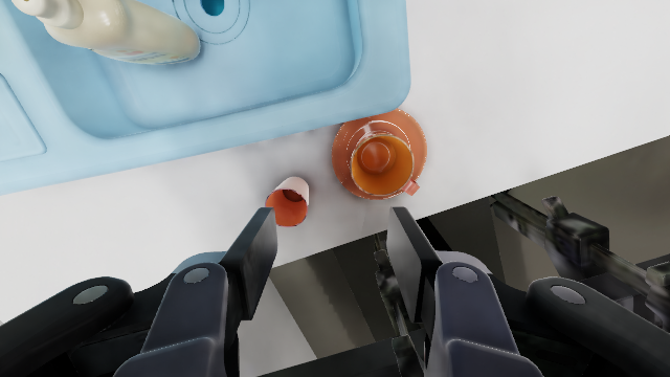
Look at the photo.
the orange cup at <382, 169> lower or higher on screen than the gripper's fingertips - Higher
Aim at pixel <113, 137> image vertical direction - Up
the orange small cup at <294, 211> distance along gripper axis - 146 mm
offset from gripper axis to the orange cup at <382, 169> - 52 mm to the right, 20 mm down
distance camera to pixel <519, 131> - 254 mm
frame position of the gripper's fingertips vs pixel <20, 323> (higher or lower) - Higher
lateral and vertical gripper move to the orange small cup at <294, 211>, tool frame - 42 mm to the left, 62 mm down
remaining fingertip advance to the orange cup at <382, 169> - 161 mm
